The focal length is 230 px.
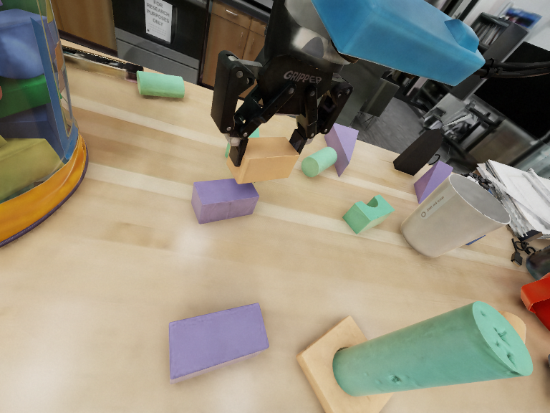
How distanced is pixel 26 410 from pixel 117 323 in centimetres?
6.4

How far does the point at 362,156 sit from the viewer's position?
56.9cm

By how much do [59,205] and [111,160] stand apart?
0.087 m

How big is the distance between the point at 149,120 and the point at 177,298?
303mm

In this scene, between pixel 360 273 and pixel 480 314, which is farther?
pixel 360 273

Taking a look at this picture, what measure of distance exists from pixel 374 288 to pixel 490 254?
13.65 inches

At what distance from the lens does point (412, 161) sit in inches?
22.28

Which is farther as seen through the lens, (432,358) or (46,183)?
(46,183)

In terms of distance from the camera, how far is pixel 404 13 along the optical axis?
0.351 ft

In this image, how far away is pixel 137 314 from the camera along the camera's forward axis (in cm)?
20.9

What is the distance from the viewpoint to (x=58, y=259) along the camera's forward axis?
0.706ft

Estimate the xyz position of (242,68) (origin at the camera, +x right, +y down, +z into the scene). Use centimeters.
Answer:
(-2.4, -10.3, 17.4)

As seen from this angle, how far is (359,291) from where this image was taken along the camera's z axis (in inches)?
12.09

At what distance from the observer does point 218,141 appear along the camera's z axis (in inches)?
16.21

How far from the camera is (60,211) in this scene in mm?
243

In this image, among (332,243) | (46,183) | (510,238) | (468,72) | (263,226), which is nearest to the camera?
(468,72)

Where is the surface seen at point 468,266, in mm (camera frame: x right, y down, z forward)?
(352, 109, 425)
